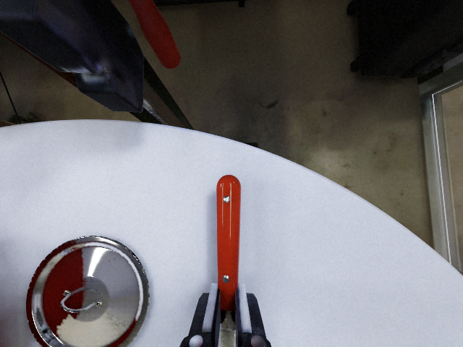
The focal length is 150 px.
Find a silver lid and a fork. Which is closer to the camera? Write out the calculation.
Silver lid: pixel (82, 290), depth ≈ 12.0 cm
Fork: pixel (226, 188), depth ≈ 9.8 cm
Depths: 9.8 < 12.0
Answer: fork
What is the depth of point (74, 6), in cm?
6.0
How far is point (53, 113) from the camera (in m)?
0.901
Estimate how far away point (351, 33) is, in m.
0.935
